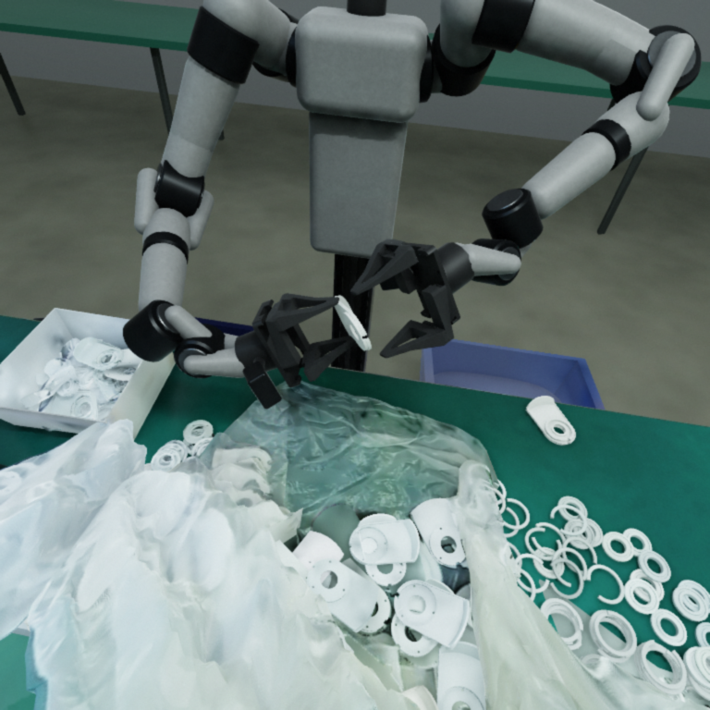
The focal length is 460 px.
Query: If you measured from the camera, would the white plastic component at 399,540 or the point at 205,584 be closer?
Result: The point at 205,584.
Query: Let me know the depth of the white split ring at 649,672. [m] Round it.
Result: About 0.52 m.
Query: Estimate the distance from the camera to the point at 352,518. [m] Round it.
Result: About 0.64 m.
Query: Camera-to-flat rounded plate at 352,324 range (m)? Round it.
Result: About 0.51 m.
Query: Can you estimate how far the point at 446,81 is from the white split ring at 649,672 (m)? Round it.
Result: About 0.83 m.
Query: Find the real distance, not the image one, between the flat rounded plate at 352,324 and the white small washer at 614,556. [m] Round it.
Result: About 0.48 m.
Query: Is the point at 543,6 farther from the camera than the point at 446,81, or is it the other way around?
Result: The point at 446,81.
Query: Depth to the white small washer at 614,556, please. [m] Round it.
Result: About 0.62 m.
